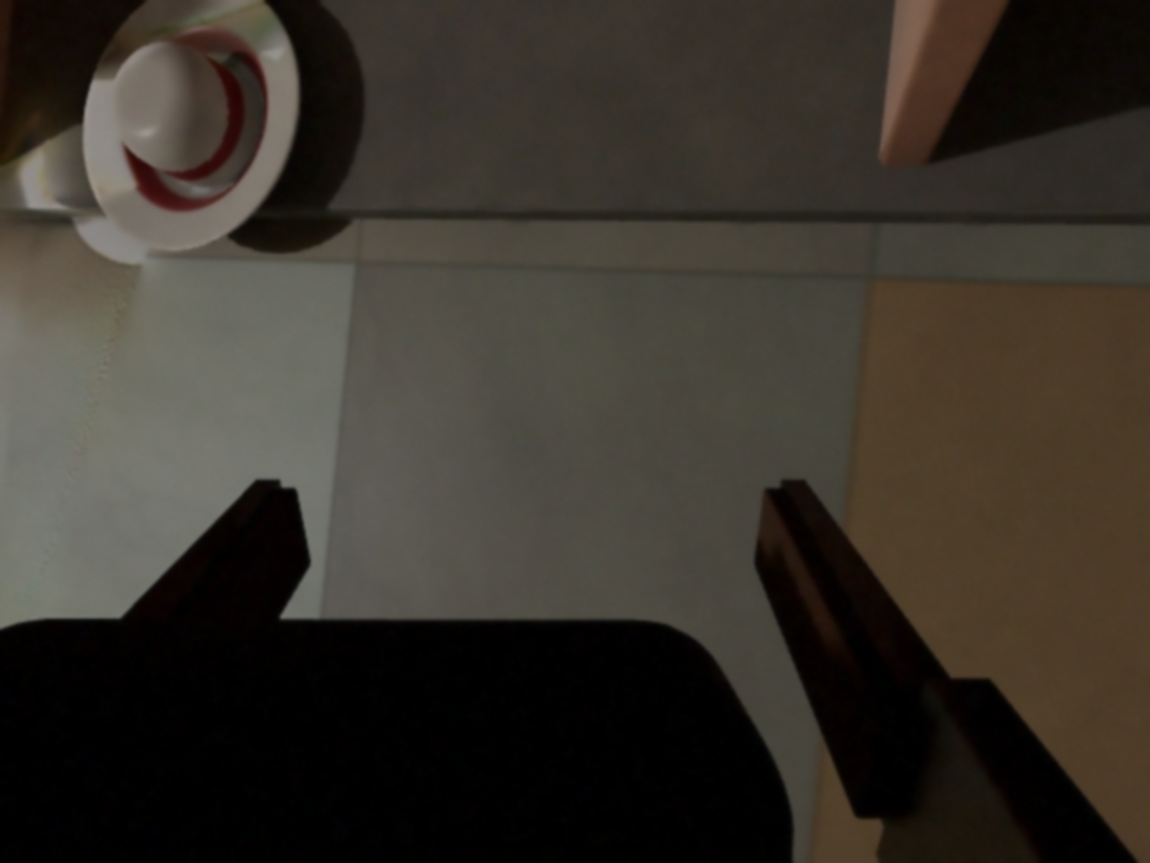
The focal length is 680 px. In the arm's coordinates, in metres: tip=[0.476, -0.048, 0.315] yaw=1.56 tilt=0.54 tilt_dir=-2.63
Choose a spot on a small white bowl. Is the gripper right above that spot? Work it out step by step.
Small white bowl: pixel (180, 121)
Going straight down, the gripper lands at: (705, 473)
Gap right in the image ≈ -0.292 m
Gap up in the image ≈ 0.202 m
Image right, in the arm's axes = (cos(yaw), sin(yaw)) = (cos(1.56), sin(1.56)) = (0.011, 1.000)
Image up, in the arm's axes = (-sin(yaw), cos(yaw)) = (-1.000, 0.011)
Move = gap right × image right + gap up × image up = -0.292 × (0.011, 1.000) + 0.202 × (-1.000, 0.011) = (-0.205, -0.290) m
New position = tip + move = (0.476, -0.048) + (-0.205, -0.290) = (0.271, -0.338) m
Length of the move = √((-0.205)² + (-0.290)²) = 0.355 m
Lined up (within 0.02 m)? 0.355 ≥ 0.02, so no
